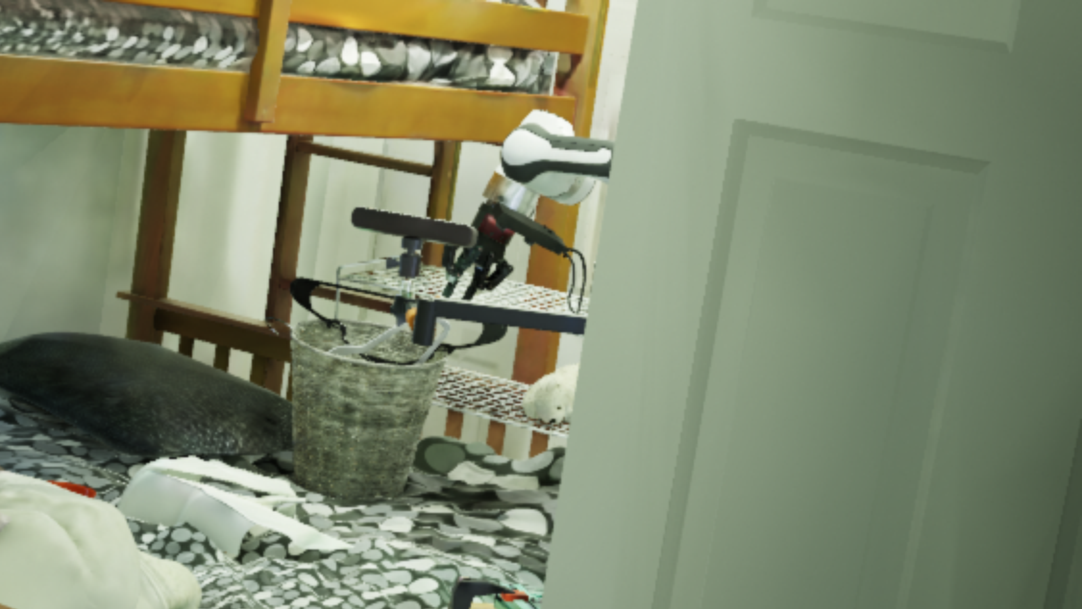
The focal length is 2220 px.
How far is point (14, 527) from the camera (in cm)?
265.7
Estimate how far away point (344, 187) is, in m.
5.502
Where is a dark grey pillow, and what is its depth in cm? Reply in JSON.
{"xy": [148, 394], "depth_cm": 392.1}
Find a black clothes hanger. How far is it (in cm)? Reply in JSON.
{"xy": [300, 294], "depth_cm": 398.9}
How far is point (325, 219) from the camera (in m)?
5.539
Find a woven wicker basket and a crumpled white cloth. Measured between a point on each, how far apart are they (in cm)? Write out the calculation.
Woven wicker basket: pixel (421, 383), depth ~ 381.7 cm
Crumpled white cloth: pixel (160, 483), depth ~ 341.0 cm
Gap in the image plane ~ 42.2 cm
Depth gap = 381.7 - 341.0 = 40.7 cm
Total distance = sqrt(gap in the image plane**2 + depth gap**2) = sqrt(42.2**2 + 40.7**2) = 58.6 cm
